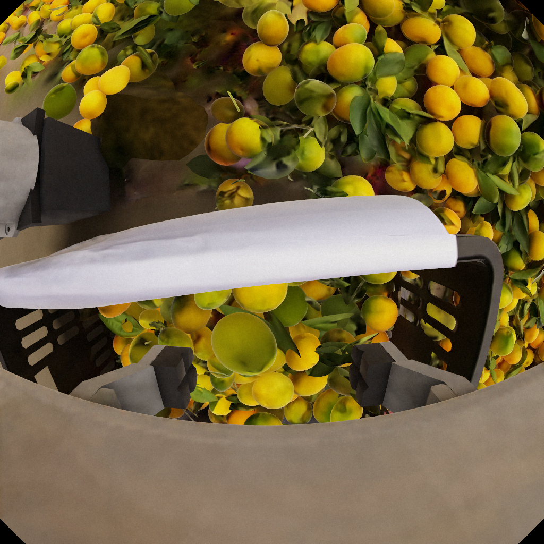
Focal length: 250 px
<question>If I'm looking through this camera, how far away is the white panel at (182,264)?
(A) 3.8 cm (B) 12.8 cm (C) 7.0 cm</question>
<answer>(B)</answer>
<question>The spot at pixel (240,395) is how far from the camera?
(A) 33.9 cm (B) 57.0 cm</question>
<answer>(A)</answer>
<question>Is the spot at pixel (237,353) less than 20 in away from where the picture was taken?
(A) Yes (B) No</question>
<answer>(A)</answer>
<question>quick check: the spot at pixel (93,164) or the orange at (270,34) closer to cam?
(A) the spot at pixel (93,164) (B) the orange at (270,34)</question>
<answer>(B)</answer>
